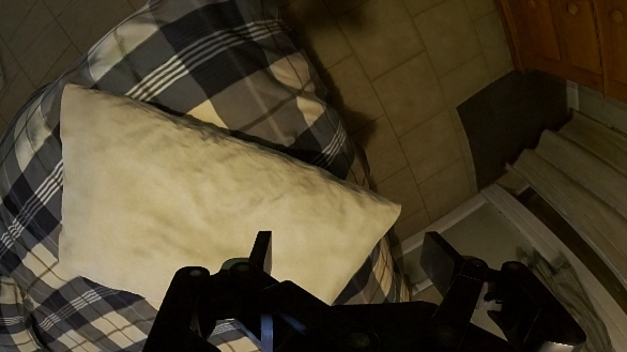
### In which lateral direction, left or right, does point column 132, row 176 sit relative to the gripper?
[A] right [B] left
B

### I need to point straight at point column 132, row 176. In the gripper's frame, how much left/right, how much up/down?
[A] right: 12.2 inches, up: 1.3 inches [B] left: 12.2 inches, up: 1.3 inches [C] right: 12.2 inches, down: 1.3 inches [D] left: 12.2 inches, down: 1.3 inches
D

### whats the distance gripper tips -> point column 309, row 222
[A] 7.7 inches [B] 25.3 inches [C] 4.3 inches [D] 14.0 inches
D

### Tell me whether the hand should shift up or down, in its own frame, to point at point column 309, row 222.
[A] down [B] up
A

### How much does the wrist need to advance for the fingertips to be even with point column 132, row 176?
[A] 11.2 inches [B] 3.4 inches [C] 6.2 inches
A

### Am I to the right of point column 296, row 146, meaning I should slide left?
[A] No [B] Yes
B

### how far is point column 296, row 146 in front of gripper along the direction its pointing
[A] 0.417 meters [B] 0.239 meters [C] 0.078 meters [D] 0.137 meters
A

